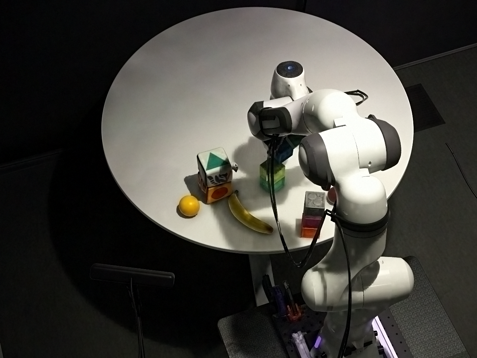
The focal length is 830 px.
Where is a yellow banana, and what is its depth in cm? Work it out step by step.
Position in the image: (233, 198)
Edge pixels: (229, 196), (263, 232)
Apparent span = sqrt((263 - 229)**2 + (232 - 196)**2) = 50 px
Physical span ~ 15.3 cm
Distance = focal length * physical span / apparent span = 830 * 15.3 / 50 = 254.0 cm
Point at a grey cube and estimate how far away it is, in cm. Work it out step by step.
Position in the image: (312, 198)
Edge pixels: (313, 217), (315, 191)
Apparent span = sqrt((315 - 313)**2 + (217 - 191)**2) = 26 px
Physical span ~ 7.4 cm
Distance = focal length * physical span / apparent span = 830 * 7.4 / 26 = 236.2 cm
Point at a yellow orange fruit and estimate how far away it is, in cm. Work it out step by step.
Position in the image: (186, 207)
Edge pixels: (181, 198), (196, 213)
Apparent span = sqrt((196 - 181)**2 + (213 - 198)**2) = 21 px
Physical span ~ 6.2 cm
Distance = focal length * physical span / apparent span = 830 * 6.2 / 21 = 245.0 cm
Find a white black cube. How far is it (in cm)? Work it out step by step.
Position in the image: (216, 159)
Edge pixels: (213, 149), (222, 183)
Apparent span = sqrt((222 - 213)**2 + (183 - 149)**2) = 35 px
Physical span ~ 10.3 cm
Distance = focal length * physical span / apparent span = 830 * 10.3 / 35 = 244.3 cm
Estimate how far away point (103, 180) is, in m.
3.419
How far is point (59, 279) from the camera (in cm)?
316.0
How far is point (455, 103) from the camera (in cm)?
365.8
